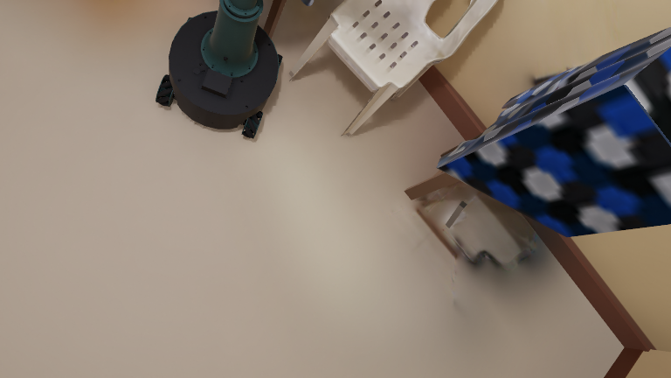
(1) Give me the depth of the spot at (276, 70). (in metres) Round it. Format: JSON
Solution: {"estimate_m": 2.2}
(2) What depth does the camera see the spot at (425, 30) at? (in metres) Round it. Format: JSON
Solution: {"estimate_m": 2.1}
(3) Tell me the distance between the spot at (205, 117) and the spot at (477, 1). (in metres) Round it. Format: JSON
Solution: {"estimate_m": 1.2}
(4) Tell me how far it is between the spot at (276, 70) and the spot at (443, 54). (in metres) Round it. Format: JSON
Solution: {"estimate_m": 0.7}
